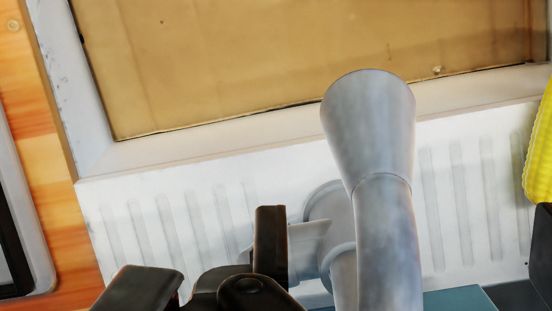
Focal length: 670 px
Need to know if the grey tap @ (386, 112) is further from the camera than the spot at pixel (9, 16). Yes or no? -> no
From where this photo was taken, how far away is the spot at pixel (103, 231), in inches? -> 16.6
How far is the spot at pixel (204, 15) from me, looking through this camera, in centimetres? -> 46.5
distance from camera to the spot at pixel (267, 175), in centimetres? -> 40.8
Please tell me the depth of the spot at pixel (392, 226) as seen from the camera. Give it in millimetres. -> 202
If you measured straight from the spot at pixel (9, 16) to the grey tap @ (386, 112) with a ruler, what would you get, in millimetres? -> 247
